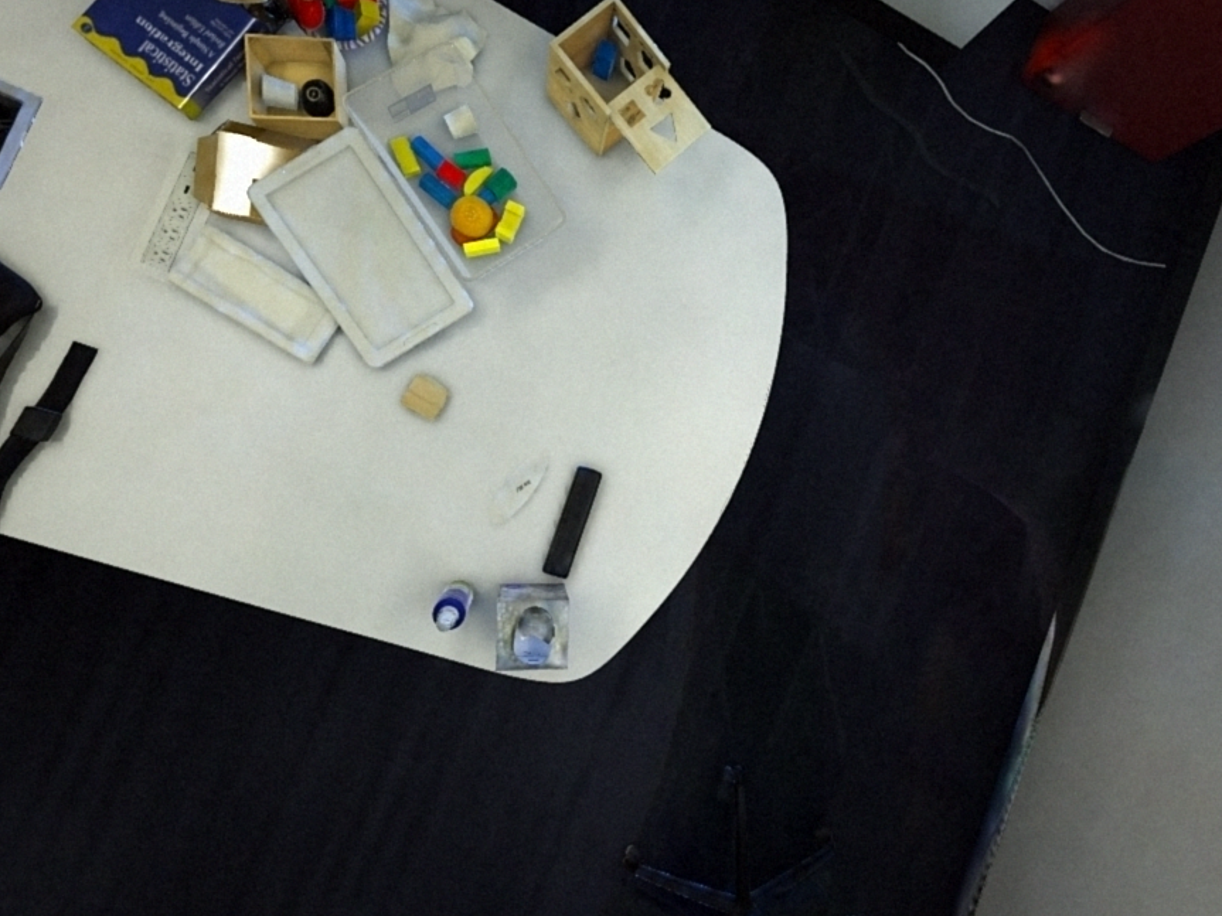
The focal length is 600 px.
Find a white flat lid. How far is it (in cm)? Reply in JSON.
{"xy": [334, 196], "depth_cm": 97.2}
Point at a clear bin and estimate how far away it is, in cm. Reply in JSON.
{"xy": [398, 89], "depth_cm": 96.9}
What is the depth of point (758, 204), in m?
1.163
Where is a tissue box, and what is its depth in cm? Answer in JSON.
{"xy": [543, 608], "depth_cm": 96.1}
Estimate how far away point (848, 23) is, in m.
2.011
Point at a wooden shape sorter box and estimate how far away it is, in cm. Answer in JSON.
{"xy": [601, 126], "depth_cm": 101.2}
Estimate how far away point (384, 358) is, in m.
1.020
